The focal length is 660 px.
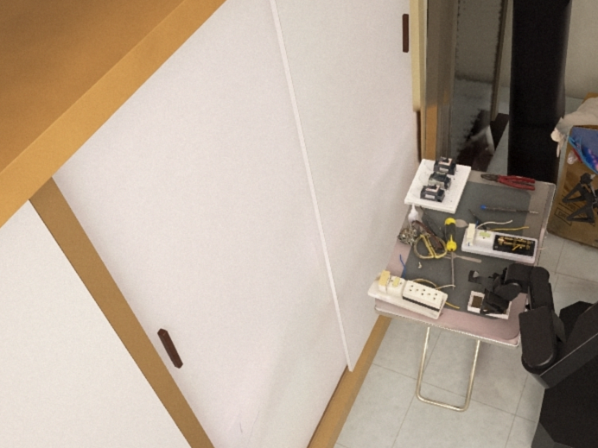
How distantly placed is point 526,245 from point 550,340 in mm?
559

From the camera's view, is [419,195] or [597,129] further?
[597,129]

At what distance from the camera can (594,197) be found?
6.704ft

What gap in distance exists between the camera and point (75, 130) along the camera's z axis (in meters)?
0.903

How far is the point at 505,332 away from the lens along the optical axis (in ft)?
6.391

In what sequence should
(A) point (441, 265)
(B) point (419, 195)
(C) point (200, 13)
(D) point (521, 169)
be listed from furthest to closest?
(D) point (521, 169)
(B) point (419, 195)
(A) point (441, 265)
(C) point (200, 13)

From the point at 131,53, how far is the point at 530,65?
205.1 centimetres

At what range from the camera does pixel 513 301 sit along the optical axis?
2.019 m

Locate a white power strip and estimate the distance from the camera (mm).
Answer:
[493,247], 2153 mm

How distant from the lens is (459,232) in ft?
7.335

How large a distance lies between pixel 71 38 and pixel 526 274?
132.7cm

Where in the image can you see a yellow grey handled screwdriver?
(451,242)

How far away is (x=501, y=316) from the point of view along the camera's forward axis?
1946mm

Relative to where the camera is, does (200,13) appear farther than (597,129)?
No

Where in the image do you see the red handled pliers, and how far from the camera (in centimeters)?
(524, 179), 234.5 centimeters

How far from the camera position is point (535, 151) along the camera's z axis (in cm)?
291.2

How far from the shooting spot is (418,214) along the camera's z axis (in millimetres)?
2316

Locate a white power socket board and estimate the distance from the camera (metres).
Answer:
(415, 302), 2.038 metres

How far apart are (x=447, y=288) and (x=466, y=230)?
0.812 ft

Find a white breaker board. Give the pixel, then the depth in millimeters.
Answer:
[439,188], 2314 millimeters

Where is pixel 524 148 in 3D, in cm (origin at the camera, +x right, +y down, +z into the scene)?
(100.2, -33.3, 292.4)

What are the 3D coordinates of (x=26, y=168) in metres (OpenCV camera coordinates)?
(-0.347, -0.070, 0.841)
